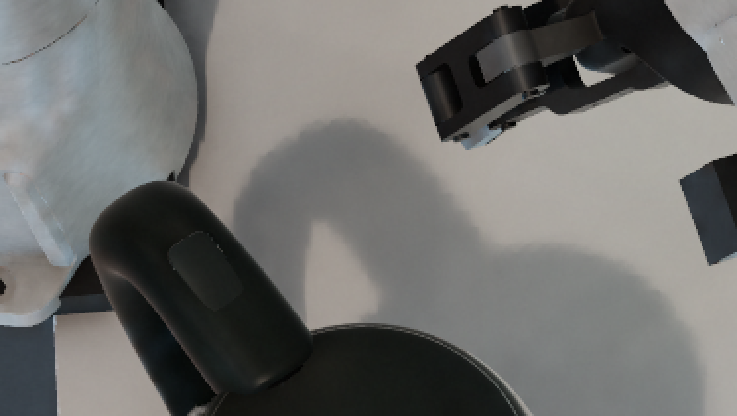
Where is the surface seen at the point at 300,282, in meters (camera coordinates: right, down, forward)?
(-0.027, 0.029, 1.396)

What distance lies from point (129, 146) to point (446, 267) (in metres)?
0.134

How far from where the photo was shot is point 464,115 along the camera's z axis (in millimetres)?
1037

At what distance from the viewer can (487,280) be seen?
139.4cm

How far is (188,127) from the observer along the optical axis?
140.6cm

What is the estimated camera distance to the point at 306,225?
1.407m

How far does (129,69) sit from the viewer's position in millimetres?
1339

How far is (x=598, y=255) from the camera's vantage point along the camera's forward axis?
4.581 feet

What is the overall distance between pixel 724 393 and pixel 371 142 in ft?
0.572

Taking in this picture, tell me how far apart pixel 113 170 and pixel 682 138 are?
0.229 m

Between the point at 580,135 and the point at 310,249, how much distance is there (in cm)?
11.7

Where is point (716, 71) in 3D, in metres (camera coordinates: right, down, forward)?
(0.093, -0.036, 0.953)

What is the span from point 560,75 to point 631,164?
0.367 metres

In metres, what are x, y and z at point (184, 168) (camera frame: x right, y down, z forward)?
(-0.073, -0.016, 1.419)

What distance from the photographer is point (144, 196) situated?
1.178 metres

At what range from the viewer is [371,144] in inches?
55.92

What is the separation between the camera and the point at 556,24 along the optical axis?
101.6 centimetres
